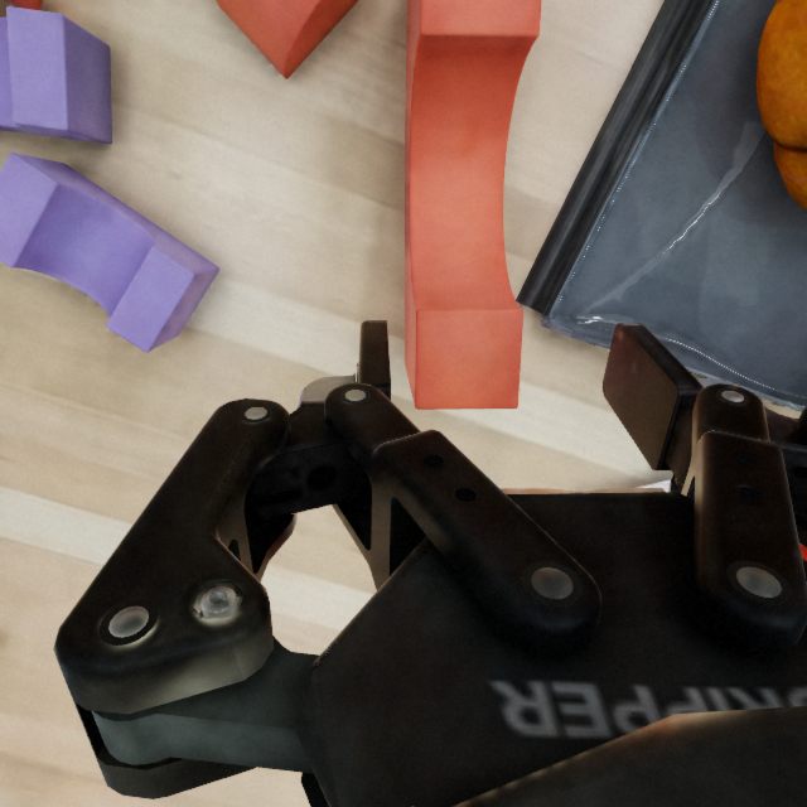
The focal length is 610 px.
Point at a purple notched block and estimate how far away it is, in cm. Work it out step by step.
Pixel: (126, 246)
Edges: (69, 284), (121, 201)
Span in the image = sqrt((121 - 69)**2 + (284 - 201)**2) = 98 px
Physical span ~ 4.0 cm
Distance from the camera = focal length * physical span / span in the image = 610 * 4.0 / 98 = 24.9 cm
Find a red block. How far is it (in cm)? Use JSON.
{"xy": [476, 343], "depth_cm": 20.5}
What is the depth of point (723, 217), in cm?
25.9
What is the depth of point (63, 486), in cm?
29.3
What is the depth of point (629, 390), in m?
0.152
